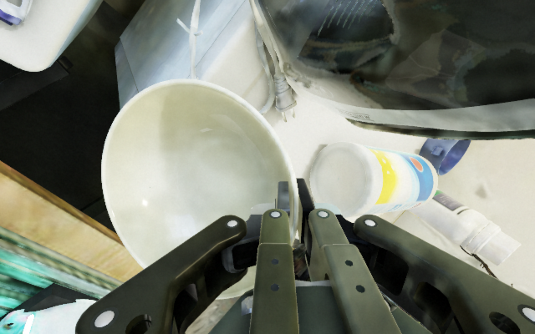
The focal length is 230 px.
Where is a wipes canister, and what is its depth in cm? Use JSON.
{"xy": [347, 164], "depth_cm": 31.8}
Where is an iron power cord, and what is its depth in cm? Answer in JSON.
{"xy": [263, 56], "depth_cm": 22.8}
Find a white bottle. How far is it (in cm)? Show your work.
Position in the image: (452, 217)
Opposite edges: (438, 232), (459, 202)
Apparent size = √((459 − 438)² + (232 − 202)²) = 37 px
True size ≈ 7.9 cm
Depth = focal length × true size / apparent size = 230 × 7.9 / 37 = 49.1 cm
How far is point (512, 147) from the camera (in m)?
0.67
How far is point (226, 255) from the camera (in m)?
0.10
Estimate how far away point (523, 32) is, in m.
0.08
